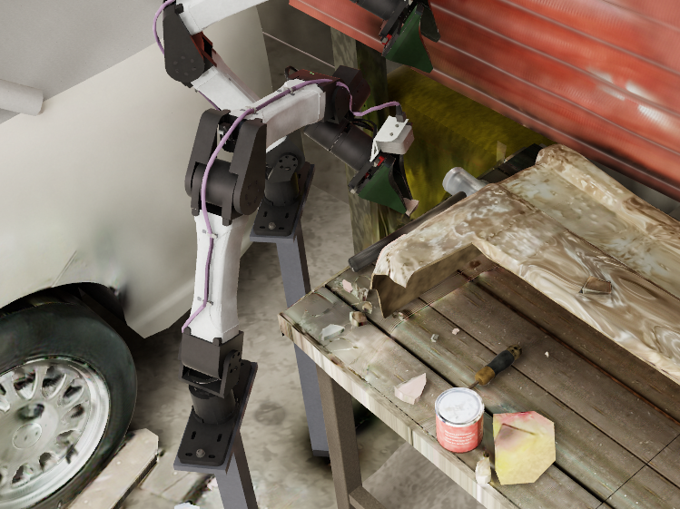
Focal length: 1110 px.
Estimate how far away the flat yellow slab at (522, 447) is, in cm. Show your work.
Physical size ~ 8.7 cm
Endpoints: (494, 449), (554, 445)
Size in the image = sqrt((554 - 494)**2 + (449 - 445)**2) = 60 px
Distance = focal length * physical size / size in the image = 1110 * 8.7 / 60 = 160.9 cm
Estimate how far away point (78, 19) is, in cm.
226.2
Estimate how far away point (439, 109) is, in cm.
238.1
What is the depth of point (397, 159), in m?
1.734
